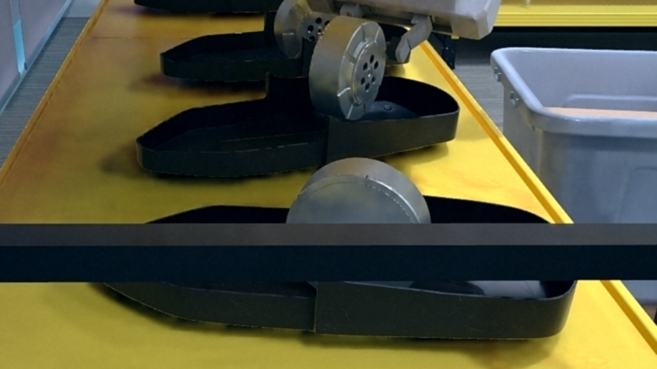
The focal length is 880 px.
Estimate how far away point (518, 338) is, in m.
0.540
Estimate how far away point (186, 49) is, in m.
1.098
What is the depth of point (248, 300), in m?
0.549
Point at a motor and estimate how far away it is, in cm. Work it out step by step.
Location: (346, 57)
Endpoints: (335, 116), (359, 18)
Size in pixels = √((359 - 335)² + (116 - 18)²) = 101 px
Real size ≈ 9.2 cm
Depth = focal length · real size / size in pixels = 880 · 9.2 / 101 = 80.2 cm
